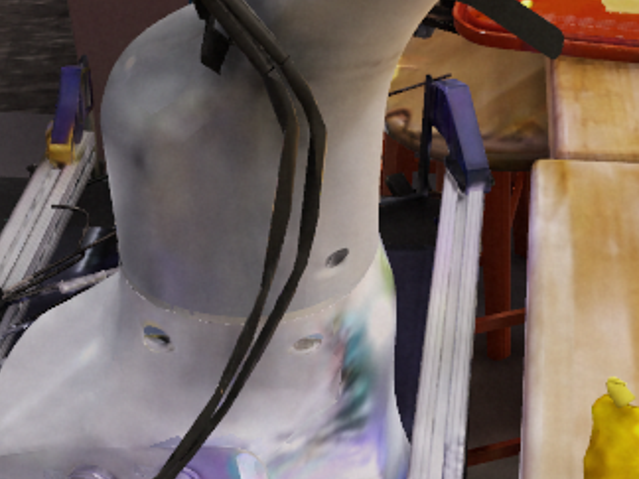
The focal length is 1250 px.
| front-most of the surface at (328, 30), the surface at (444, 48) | The surface at (328, 30). |
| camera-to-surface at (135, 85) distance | 461 mm. |
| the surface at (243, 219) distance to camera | 461 mm. |
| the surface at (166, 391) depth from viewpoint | 517 mm. |
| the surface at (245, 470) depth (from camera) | 511 mm. |
